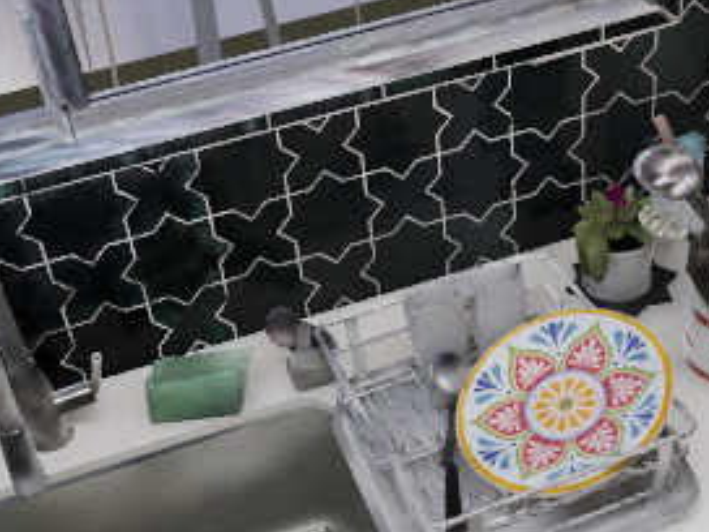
Prompt: Which is nearest the camera out of the floral plate at column 556, row 415 and point column 241, row 277? Reply in plain English.
Response: When the floral plate at column 556, row 415 and point column 241, row 277 are compared by distance to the camera, the closer is the floral plate at column 556, row 415.

Prompt: Distance of point column 87, row 243 from camera < 4 feet? Yes or no?
Response: No

Prompt: I'd like the distance from the camera to the small potted plant at column 619, row 236. Give it in feet. Reply in plain English.
Response: Relative to the camera, the small potted plant at column 619, row 236 sits at a depth of 5.5 feet.

Prompt: How far does point column 212, row 309 lie from the point of view of this shot, in feet? Reply in plain English.
Response: In camera coordinates, point column 212, row 309 has a depth of 5.8 feet.

Prompt: Looking at this photo, what's the depth of point column 493, row 342, in feet? Reply in plain English.
Response: The camera is separated from point column 493, row 342 by 5.4 feet.

Prompt: Say the depth of point column 256, row 298. Give it in feet. Reply in plain English.
Response: From where the picture was taken, point column 256, row 298 is about 5.8 feet away.

Prompt: Tell me the distance from the viewpoint to point column 452, row 165. Give it in feet. Reply in plain English.
Response: Point column 452, row 165 is at a depth of 5.7 feet.

